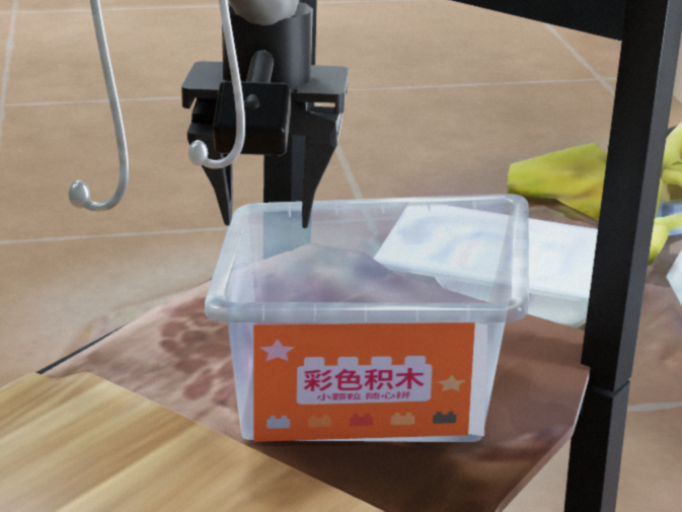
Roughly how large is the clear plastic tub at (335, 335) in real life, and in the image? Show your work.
True size: about 19.9 cm
Opposite edges: (208, 317), (523, 317)
Size in pixels = 523 - 208 = 315 px
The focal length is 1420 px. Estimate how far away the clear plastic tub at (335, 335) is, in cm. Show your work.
Distance = focal length * true size / size in pixels = 1420 * 19.9 / 315 = 89.7 cm
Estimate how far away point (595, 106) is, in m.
2.792
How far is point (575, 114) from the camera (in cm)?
275.4
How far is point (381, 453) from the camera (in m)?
0.949
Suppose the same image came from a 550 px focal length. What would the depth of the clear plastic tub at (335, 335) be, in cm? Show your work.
Distance = focal length * true size / size in pixels = 550 * 19.9 / 315 = 34.7 cm
